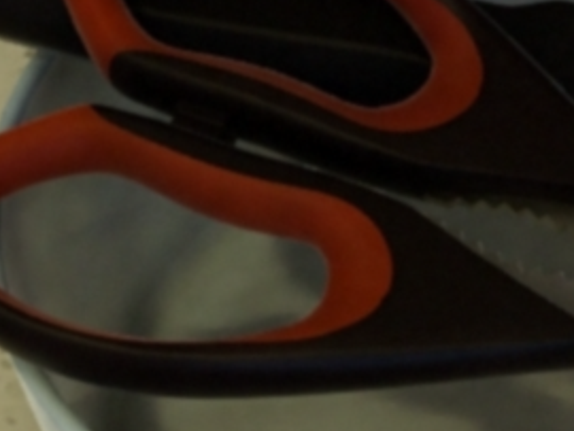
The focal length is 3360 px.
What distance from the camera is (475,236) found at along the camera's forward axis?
0.62 metres

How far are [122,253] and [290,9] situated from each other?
0.238ft

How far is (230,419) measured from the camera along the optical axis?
0.60 meters

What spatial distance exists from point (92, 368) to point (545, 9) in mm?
100

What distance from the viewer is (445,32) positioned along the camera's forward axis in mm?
536

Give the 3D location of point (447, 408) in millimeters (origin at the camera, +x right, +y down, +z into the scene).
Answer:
(28, 34, 596)

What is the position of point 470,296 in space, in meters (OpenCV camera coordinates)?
(0.028, 0.012, 0.513)

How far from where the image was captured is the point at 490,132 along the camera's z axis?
52.5cm

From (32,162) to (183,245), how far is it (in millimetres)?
93

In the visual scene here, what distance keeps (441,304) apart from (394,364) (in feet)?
0.04

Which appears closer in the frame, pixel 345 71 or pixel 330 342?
pixel 330 342

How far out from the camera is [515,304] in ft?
1.68

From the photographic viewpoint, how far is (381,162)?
0.53 meters

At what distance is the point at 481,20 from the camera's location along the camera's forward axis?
53.5 cm

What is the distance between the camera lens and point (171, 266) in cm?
62.1
